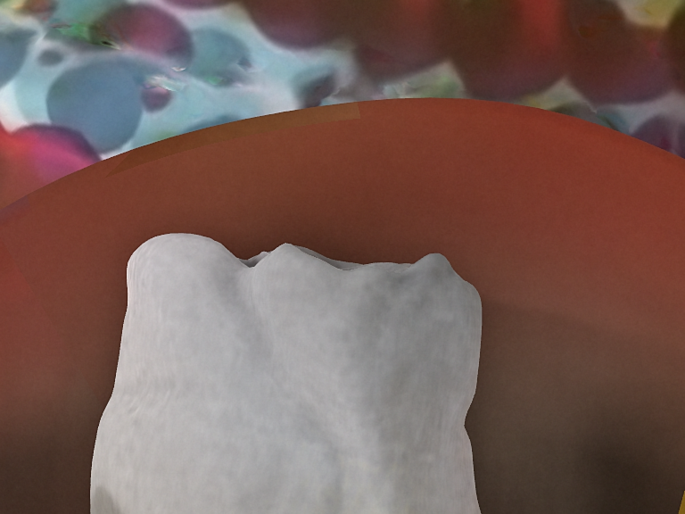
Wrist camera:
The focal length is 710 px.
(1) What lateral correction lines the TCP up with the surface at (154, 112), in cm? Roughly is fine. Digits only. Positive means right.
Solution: -5
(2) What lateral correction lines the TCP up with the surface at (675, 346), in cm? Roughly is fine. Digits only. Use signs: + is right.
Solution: 7
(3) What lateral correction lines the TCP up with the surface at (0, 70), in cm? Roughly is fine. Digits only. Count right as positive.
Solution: -9
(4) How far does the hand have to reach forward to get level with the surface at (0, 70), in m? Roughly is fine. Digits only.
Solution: 0.12
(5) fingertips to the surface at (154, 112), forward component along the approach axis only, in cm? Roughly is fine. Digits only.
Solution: 11
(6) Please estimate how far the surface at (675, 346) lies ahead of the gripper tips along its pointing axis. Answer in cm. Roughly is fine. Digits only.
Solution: 5
